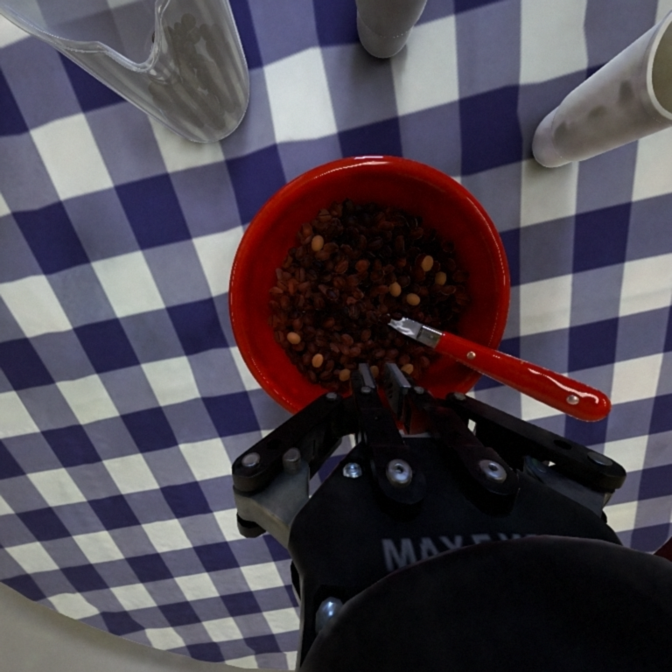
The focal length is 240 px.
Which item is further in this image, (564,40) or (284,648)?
(284,648)

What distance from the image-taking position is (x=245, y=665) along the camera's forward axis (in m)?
0.328

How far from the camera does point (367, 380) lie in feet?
0.449

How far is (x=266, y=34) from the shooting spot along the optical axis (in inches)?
5.73

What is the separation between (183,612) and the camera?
0.298 meters

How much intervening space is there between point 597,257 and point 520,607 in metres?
0.259

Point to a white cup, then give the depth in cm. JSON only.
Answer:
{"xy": [631, 87], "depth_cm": 10.3}

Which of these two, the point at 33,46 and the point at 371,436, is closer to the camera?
the point at 371,436

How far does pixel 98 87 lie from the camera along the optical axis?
0.152m

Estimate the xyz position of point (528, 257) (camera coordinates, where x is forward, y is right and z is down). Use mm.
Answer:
(184, 150, -61)

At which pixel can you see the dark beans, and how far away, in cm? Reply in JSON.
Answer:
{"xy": [362, 346], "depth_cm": 17.3}

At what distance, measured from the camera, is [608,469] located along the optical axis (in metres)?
0.075

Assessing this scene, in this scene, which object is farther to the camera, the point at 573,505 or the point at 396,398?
the point at 396,398

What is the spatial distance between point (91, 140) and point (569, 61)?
31.7 cm

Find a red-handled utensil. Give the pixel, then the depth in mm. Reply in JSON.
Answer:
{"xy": [531, 376], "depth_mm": 130}

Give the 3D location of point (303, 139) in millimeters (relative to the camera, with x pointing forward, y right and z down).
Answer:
(161, -22, -134)

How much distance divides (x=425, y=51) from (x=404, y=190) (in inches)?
4.04

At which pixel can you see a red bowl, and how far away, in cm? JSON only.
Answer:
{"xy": [276, 215], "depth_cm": 12.4}

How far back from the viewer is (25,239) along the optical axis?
17.6cm

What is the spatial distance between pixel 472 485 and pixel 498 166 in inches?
8.07

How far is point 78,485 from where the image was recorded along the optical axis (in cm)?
24.0
